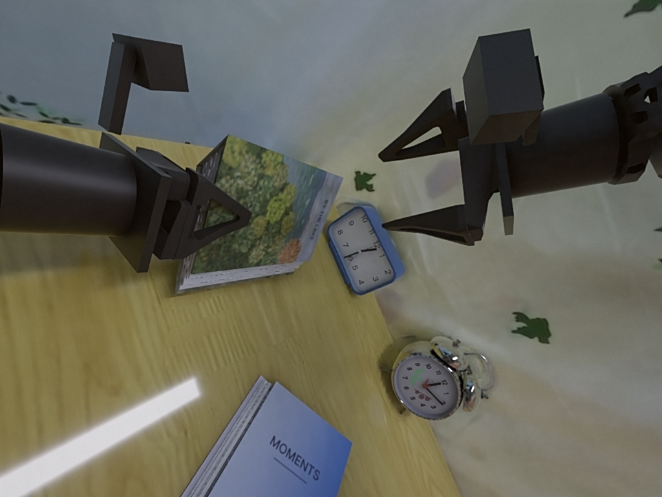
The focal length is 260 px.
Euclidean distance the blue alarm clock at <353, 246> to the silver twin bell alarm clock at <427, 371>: 23.5 cm
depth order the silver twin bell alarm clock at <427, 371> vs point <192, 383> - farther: the silver twin bell alarm clock at <427, 371>
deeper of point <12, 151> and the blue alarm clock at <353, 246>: the blue alarm clock at <353, 246>
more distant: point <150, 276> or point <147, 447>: point <150, 276>
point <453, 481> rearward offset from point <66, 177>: 32.3 cm
